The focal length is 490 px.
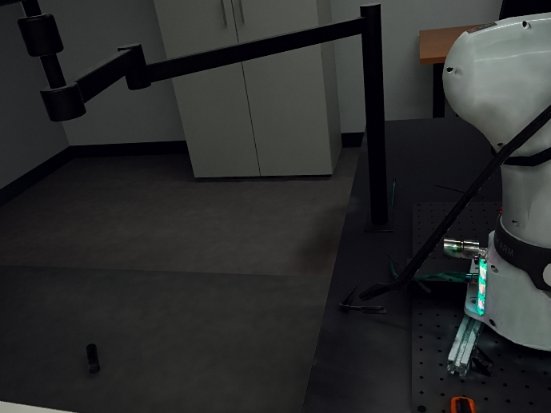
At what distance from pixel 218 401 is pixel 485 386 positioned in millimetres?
1140

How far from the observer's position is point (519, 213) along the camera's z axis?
0.569 meters

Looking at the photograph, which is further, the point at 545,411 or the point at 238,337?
the point at 238,337

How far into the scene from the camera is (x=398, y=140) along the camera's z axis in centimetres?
144.1

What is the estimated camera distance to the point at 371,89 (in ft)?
2.938

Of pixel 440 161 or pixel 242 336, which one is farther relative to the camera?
pixel 242 336

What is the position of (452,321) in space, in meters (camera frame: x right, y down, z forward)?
(0.264, 0.172, 0.737)

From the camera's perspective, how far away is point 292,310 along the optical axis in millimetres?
1944

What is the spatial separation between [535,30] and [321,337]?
0.504m

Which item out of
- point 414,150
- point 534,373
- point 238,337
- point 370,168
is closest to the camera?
point 534,373

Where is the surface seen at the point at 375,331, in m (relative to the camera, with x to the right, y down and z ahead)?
(0.154, 0.193, 0.757)

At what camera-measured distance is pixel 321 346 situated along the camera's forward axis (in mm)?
745

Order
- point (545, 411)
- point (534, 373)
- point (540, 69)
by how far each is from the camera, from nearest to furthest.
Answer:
point (540, 69) < point (545, 411) < point (534, 373)

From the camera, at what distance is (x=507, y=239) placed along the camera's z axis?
594 millimetres

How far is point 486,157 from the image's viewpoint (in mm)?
1254

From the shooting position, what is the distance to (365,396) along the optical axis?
653 millimetres

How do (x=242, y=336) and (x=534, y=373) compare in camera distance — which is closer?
(x=534, y=373)

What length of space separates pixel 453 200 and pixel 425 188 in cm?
8.4

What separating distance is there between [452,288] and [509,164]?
11.22 inches

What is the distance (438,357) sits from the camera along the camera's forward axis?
0.679m

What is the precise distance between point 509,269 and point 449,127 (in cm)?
95.2

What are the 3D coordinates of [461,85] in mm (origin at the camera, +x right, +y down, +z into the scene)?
(189, -124, 501)

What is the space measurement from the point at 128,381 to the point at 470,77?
160.9 centimetres
